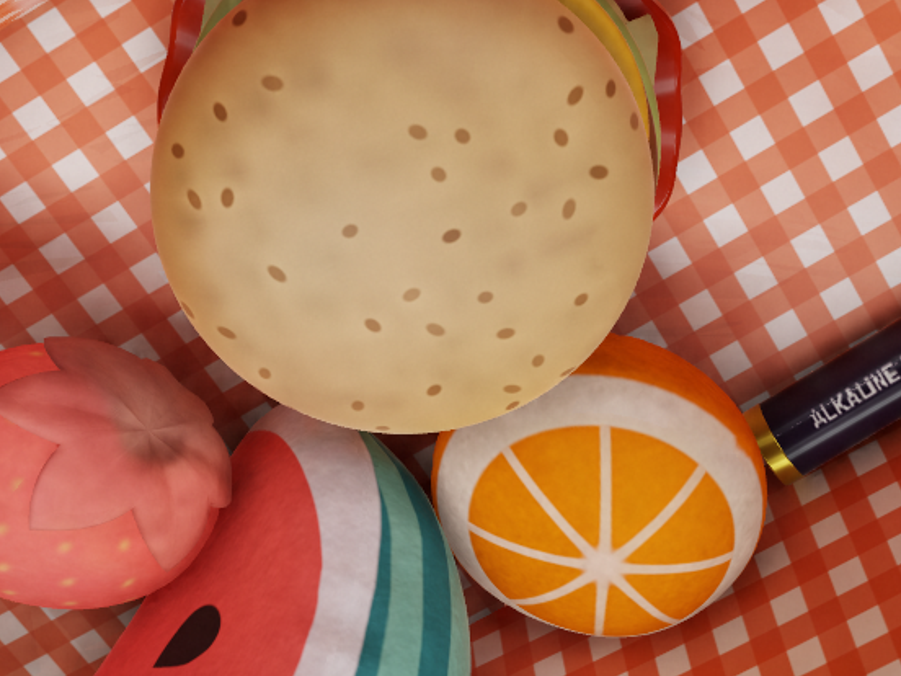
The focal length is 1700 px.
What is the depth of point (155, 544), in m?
0.254
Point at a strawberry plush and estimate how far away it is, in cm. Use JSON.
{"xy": [87, 472], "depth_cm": 24.5}
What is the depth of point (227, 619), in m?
0.255
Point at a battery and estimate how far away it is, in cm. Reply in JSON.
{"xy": [877, 395], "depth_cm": 27.8}
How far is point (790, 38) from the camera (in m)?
0.267
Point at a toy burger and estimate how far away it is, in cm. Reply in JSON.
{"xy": [386, 90], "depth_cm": 20.4}
